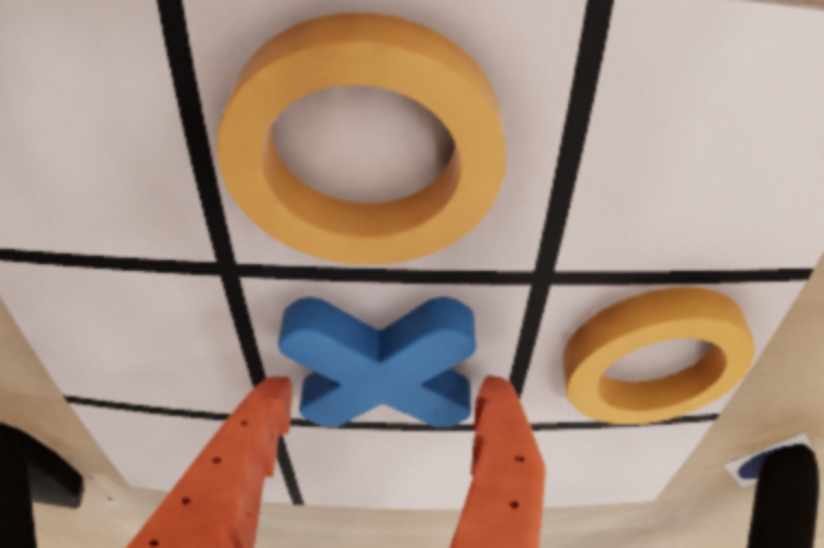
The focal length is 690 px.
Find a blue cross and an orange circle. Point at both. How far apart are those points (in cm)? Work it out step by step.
Blue cross: at (447, 338), depth ≈ 12.5 cm
Orange circle: at (716, 373), depth ≈ 13.9 cm
Offset in the image plane ≈ 6.2 cm
Depth offset = 13.9 - 12.5 = 1.4 cm
Distance = √(offset in the image plane² + depth offset²) = √(6.2² + 1.4²) = 6.4 cm
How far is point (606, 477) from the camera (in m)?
0.190
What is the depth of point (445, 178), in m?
0.106
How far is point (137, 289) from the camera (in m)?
0.131
